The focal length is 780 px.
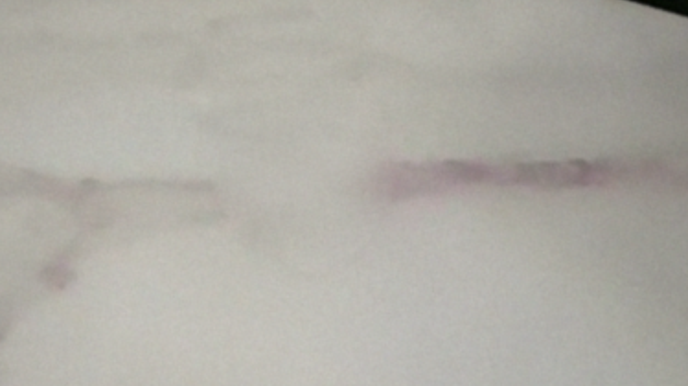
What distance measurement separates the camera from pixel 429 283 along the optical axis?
16.46 inches

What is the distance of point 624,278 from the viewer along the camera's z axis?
0.434 m

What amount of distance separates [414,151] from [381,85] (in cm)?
5.4

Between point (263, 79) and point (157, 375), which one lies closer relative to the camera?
point (157, 375)

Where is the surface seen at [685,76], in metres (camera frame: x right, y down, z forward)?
(0.221, -0.075, 0.527)

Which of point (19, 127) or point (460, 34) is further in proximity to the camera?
point (460, 34)

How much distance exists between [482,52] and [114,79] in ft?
0.771

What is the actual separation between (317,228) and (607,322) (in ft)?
0.531

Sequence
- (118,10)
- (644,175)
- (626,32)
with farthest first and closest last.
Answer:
(626,32) → (118,10) → (644,175)

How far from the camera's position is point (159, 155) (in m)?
0.446

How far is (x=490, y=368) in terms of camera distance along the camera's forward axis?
394 millimetres

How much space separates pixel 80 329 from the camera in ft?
1.248

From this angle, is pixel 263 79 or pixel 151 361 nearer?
pixel 151 361

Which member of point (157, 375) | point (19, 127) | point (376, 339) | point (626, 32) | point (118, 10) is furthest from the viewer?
point (626, 32)

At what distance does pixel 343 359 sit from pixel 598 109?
23.8 centimetres

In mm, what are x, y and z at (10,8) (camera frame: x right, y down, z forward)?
(-215, -119, 498)

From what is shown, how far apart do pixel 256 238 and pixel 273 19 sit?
16.8 centimetres

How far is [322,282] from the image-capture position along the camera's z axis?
411 mm

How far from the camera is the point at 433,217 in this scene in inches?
17.42

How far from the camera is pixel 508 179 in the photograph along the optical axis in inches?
18.26

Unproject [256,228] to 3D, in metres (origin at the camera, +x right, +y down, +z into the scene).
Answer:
(-0.048, 0.020, 0.425)

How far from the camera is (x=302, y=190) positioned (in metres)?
0.443

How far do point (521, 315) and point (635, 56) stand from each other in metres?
0.218
